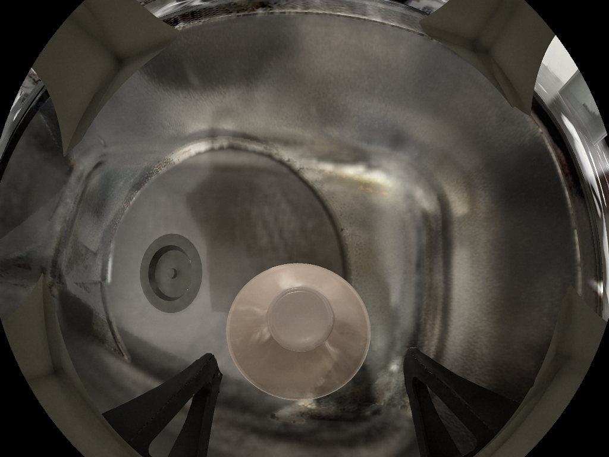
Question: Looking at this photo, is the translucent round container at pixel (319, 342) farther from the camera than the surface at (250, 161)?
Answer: no

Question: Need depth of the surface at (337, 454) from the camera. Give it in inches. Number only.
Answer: 4.9

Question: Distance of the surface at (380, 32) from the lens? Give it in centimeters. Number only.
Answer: 9.6

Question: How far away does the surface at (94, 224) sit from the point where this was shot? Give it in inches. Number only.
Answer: 8.2

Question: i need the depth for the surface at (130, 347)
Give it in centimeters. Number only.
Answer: 16.6

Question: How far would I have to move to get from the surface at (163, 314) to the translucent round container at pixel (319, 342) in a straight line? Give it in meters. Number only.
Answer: 0.160

